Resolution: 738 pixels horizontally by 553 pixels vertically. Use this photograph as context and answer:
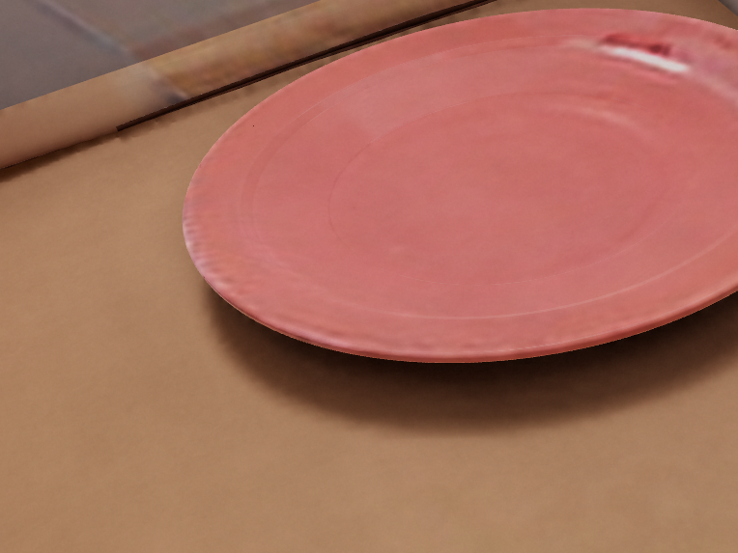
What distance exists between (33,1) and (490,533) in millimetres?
138

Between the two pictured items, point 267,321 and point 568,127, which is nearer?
point 267,321

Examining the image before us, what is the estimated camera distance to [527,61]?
8.90 inches

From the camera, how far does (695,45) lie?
215 millimetres

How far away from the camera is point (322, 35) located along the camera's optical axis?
0.841 ft

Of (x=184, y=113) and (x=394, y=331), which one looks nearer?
(x=394, y=331)

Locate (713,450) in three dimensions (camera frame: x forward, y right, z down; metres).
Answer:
(0.155, 0.040, 0.020)

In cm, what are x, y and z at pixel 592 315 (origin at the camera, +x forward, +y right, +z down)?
(16.2, 2.7, 0.5)

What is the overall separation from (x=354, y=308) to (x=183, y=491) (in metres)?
0.032

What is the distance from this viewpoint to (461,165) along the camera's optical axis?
0.211 m

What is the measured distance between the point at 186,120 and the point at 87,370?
2.71 inches

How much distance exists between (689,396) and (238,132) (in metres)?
0.089

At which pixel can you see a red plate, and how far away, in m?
[696, 194], 0.186 m

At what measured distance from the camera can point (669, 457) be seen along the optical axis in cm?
15.6

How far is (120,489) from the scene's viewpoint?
175 millimetres

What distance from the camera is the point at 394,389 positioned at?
0.581 feet

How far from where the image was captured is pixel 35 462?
184mm

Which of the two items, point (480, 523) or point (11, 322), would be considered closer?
point (480, 523)
